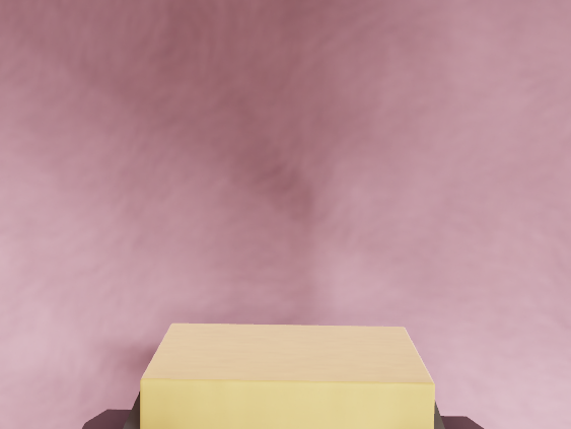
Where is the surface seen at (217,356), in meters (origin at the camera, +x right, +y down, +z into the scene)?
(-0.009, 0.019, 0.143)

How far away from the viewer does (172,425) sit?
5.17 inches

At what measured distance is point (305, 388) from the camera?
131mm

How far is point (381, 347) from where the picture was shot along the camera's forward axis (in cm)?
15.1

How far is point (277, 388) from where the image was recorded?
0.131 meters

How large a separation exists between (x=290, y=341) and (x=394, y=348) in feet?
0.048

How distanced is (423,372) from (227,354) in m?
0.026

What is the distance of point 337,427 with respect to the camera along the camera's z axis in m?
0.131

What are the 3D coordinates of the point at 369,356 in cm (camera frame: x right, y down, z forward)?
(1.1, 1.9, 14.5)

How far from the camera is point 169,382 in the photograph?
131 mm

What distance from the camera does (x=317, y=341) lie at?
0.154 meters

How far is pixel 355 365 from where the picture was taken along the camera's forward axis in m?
0.139

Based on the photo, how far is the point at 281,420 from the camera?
0.131 m

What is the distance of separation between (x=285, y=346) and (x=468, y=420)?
27 mm

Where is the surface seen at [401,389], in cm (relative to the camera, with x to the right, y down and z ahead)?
(1.4, 2.1, 13.1)
